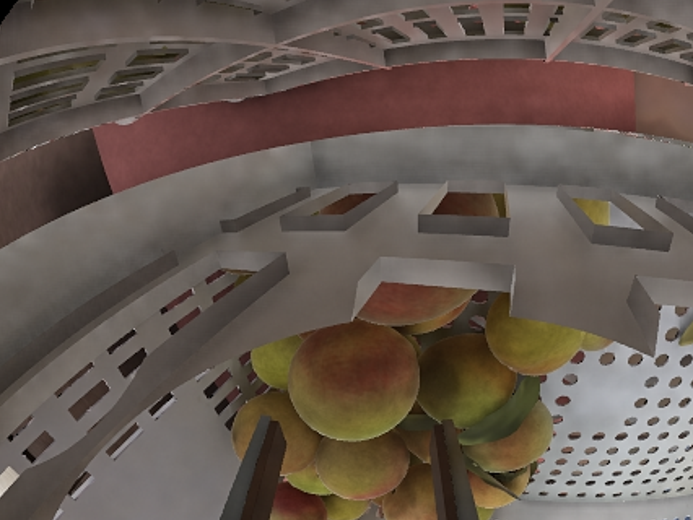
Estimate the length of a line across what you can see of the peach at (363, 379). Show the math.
Actual size ≈ 5.0 cm
Opposite edges: (287, 379), (419, 379)
Apparent size = 419 − 287 = 132 px
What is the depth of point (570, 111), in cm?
20.1
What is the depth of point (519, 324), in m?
0.115
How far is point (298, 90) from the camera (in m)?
0.170
